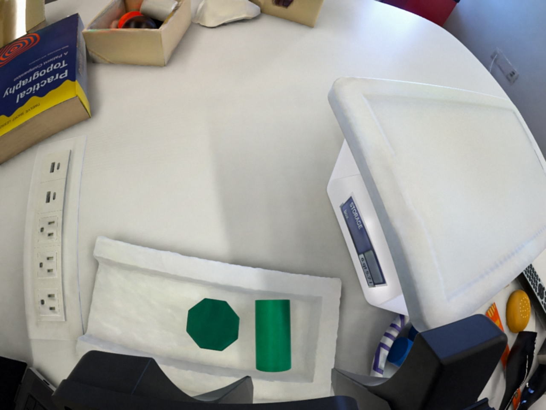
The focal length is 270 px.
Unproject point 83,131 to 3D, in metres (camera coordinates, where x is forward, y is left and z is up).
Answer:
(0.263, 0.230, 0.089)

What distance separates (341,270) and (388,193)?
4.99 inches

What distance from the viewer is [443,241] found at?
0.508ft

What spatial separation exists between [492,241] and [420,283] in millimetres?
98

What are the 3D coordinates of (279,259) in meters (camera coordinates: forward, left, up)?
(0.255, -0.006, -0.053)

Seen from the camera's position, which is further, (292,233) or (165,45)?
(165,45)

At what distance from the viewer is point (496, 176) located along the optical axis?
0.195 m

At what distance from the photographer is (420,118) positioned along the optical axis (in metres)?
0.196

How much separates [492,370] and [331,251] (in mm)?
230

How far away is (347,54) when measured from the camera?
15.77 inches

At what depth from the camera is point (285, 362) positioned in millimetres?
186

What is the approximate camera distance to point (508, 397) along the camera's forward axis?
204mm

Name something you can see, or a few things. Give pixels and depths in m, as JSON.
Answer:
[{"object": "green cylinder", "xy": [269, 323], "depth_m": 0.195}, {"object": "green block", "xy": [216, 326], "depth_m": 0.176}, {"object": "round toy", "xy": [522, 308], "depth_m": 0.269}]

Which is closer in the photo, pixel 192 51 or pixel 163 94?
pixel 163 94

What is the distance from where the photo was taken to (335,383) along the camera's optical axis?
12.0cm

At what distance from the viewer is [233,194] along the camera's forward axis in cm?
27.0

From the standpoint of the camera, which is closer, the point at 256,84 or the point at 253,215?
the point at 253,215

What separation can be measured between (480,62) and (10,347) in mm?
1156
